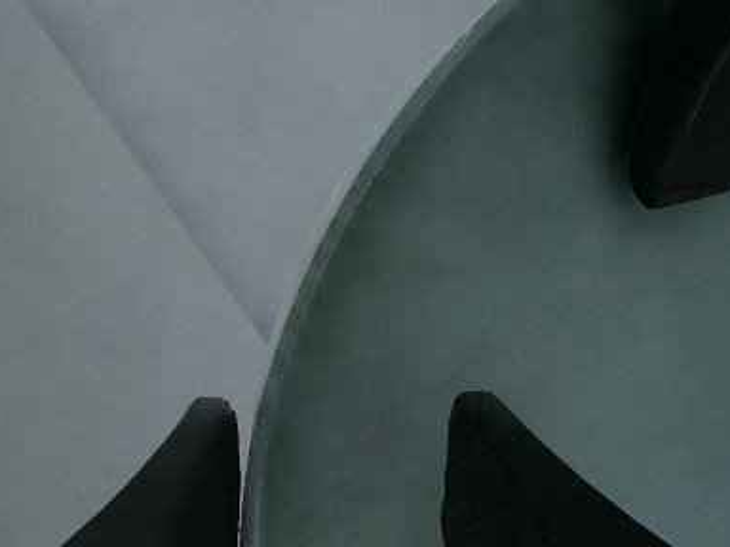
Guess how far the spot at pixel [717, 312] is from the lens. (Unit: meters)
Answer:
0.170 m
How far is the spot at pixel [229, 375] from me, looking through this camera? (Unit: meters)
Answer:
0.463 m
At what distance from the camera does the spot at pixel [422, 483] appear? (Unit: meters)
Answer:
0.147 m
